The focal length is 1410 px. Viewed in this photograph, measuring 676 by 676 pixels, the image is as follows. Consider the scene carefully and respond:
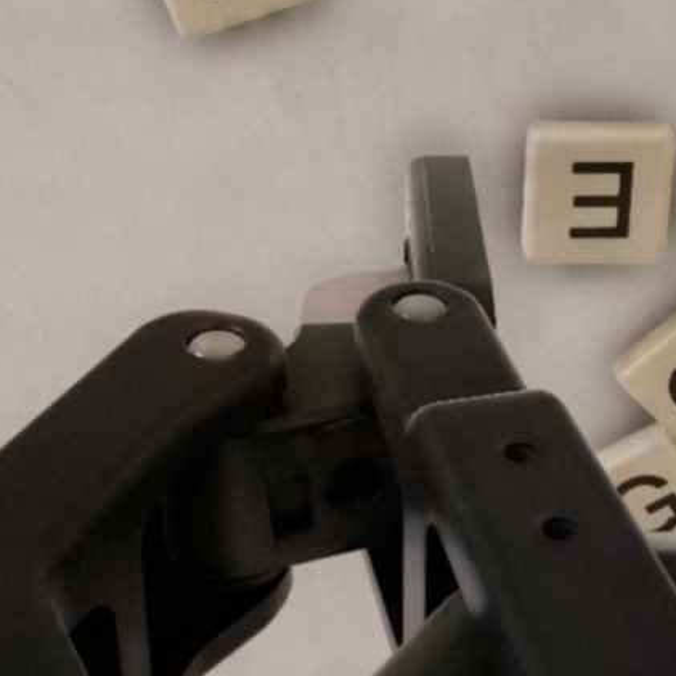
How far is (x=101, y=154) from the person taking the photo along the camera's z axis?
187 millimetres

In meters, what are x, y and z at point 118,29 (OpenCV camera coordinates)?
(-0.028, -0.039, 0.178)

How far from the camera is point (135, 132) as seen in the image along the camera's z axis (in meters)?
0.185

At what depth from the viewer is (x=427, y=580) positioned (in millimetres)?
107

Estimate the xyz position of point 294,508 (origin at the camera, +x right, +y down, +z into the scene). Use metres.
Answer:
(-0.004, 0.015, 0.126)

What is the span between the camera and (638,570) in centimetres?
8.8

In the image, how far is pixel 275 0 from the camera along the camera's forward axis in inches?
6.73

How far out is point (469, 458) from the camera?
0.099m

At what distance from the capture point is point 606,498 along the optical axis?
0.311 ft

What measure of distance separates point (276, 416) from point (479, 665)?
3.6cm

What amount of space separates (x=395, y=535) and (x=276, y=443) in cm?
1.7

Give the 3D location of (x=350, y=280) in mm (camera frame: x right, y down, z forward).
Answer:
(1, -6, 144)

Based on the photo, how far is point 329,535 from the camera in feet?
0.422

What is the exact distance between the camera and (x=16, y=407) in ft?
0.678
